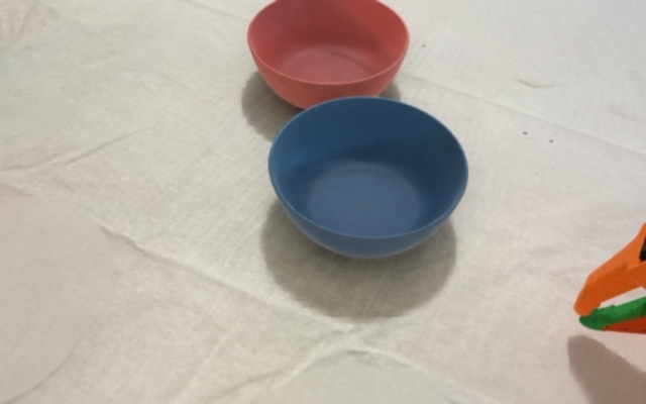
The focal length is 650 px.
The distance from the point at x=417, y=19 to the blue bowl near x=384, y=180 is 21 cm.
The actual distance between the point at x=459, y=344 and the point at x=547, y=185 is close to 15 cm.
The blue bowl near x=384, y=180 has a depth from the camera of 46 cm.
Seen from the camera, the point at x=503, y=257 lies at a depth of 42 cm.
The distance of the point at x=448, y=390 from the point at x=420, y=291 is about 7 cm.
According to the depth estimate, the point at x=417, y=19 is 60 cm from the camera.
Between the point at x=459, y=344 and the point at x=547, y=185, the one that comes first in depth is the point at x=459, y=344.
